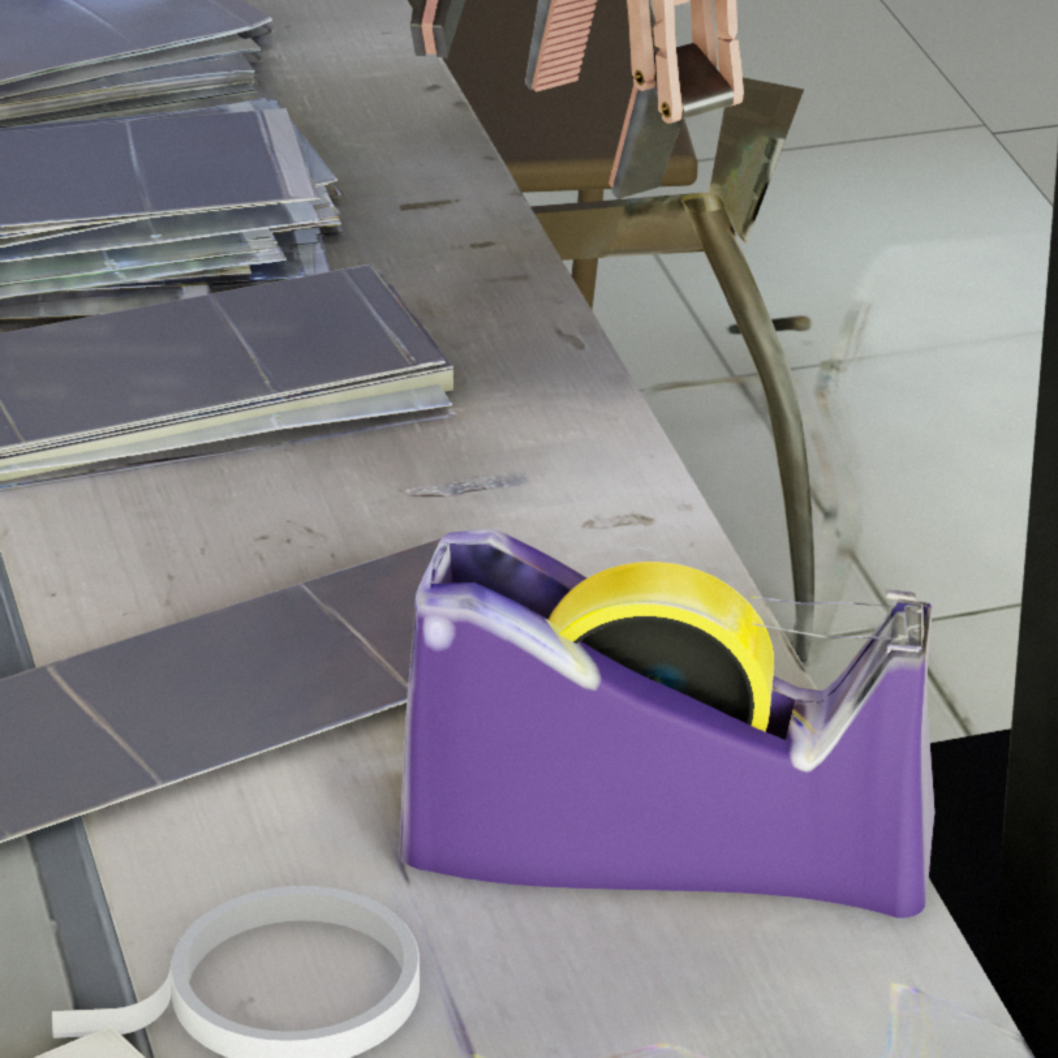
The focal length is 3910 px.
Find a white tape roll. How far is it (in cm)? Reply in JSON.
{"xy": [197, 942], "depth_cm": 142.3}
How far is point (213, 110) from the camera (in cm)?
195.6
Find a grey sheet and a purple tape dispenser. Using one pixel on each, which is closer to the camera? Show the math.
Grey sheet: pixel (357, 312), depth: about 180.6 cm
Purple tape dispenser: pixel (662, 766), depth: about 145.0 cm
Compare the depths: 145.0 < 180.6
Answer: purple tape dispenser
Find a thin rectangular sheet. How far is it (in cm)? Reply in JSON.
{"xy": [35, 28], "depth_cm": 204.3}
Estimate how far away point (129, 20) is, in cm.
206.9
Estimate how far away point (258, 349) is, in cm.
177.3
